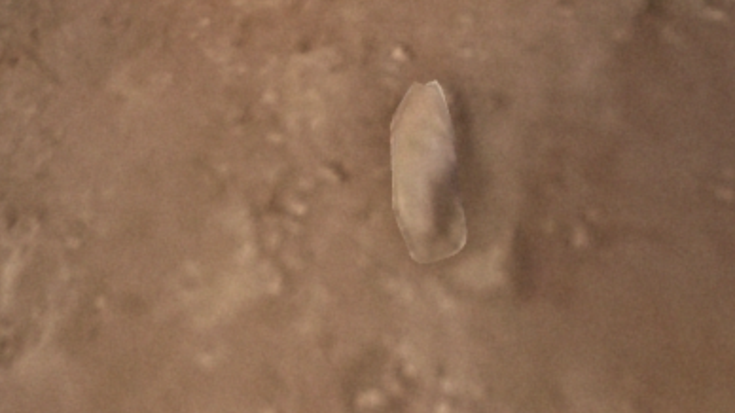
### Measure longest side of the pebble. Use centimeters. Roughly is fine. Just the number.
4

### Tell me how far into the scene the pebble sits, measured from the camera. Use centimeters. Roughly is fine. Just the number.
7

